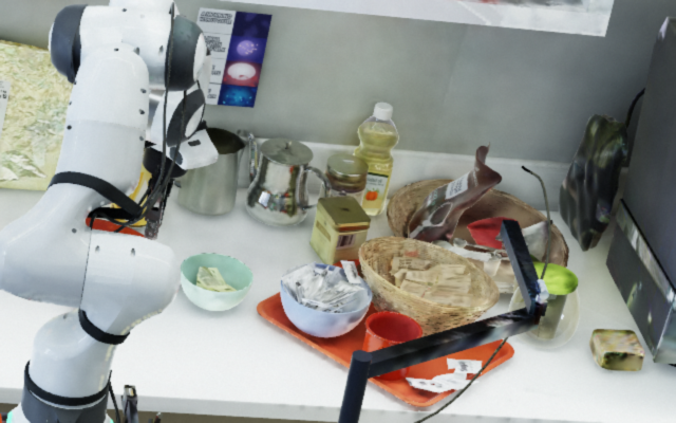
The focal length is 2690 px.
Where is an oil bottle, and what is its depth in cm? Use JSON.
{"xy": [380, 162], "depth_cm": 464.9}
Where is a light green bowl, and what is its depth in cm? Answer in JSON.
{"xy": [235, 291], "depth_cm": 430.6}
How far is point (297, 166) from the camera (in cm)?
456.3
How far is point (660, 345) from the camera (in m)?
4.38
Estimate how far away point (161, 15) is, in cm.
371.5
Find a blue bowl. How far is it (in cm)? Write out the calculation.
Location: (329, 300)
Endpoints: (282, 300), (371, 297)
Span in pixels = √((371 - 282)² + (300 - 297)²) = 89 px
Real span ≈ 14.9 cm
Depth = focal length · real span / span in pixels = 2690 · 14.9 / 89 = 450.3 cm
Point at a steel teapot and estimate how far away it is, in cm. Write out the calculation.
Location: (282, 198)
Endpoints: (286, 226), (289, 138)
Span in pixels = √((289 - 286)² + (226 - 138)²) = 88 px
Real span ≈ 15.1 cm
Depth = focal length · real span / span in pixels = 2690 · 15.1 / 88 = 461.6 cm
